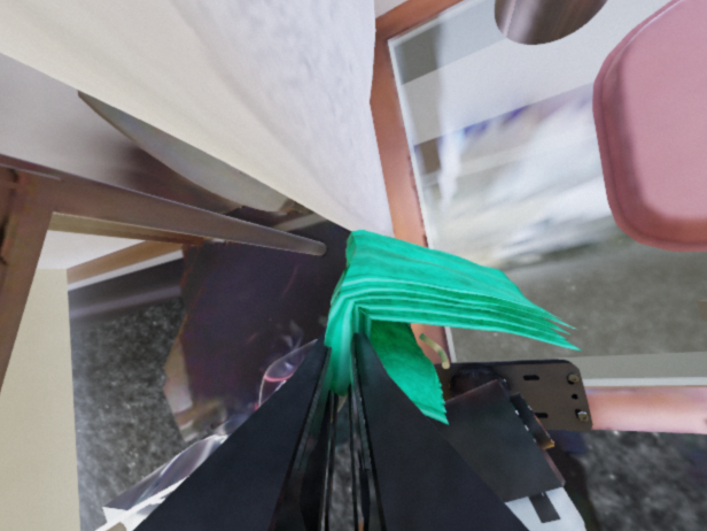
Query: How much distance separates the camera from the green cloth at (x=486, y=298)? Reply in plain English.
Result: The camera's distance to the green cloth at (x=486, y=298) comes out to 12.3 centimeters.
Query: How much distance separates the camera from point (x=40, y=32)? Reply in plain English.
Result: The camera's distance to point (x=40, y=32) comes out to 8.8 centimeters.
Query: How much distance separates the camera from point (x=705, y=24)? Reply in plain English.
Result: The camera's distance to point (x=705, y=24) comes out to 18.5 centimeters.
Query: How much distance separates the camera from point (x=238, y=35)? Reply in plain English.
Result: The camera's distance to point (x=238, y=35) comes out to 10.0 centimeters.
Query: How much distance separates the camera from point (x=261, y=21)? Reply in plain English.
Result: The camera's distance to point (x=261, y=21) comes out to 10.7 centimeters.
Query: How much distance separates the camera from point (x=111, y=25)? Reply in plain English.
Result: The camera's distance to point (x=111, y=25) comes out to 7.9 centimeters.
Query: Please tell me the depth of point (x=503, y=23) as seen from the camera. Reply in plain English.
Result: The distance from the camera to point (x=503, y=23) is 28.8 centimeters.
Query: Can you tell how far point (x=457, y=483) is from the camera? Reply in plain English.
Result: The picture puts point (x=457, y=483) at a depth of 3.5 centimeters.
